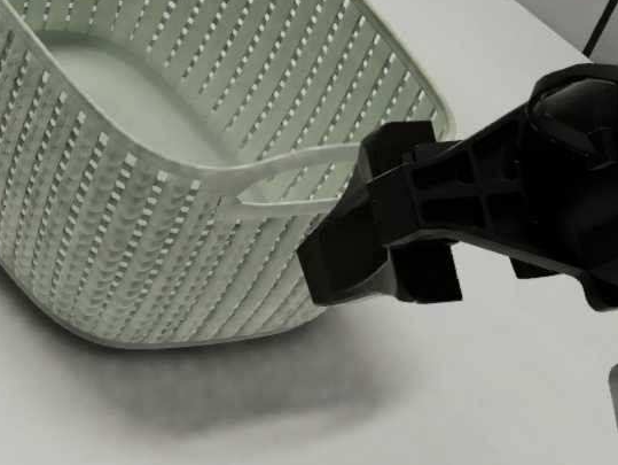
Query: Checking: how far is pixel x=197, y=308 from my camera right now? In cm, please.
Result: 103.0 cm
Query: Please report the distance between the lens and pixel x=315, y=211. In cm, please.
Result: 101.8 cm
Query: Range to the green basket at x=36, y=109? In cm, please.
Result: 100.4 cm
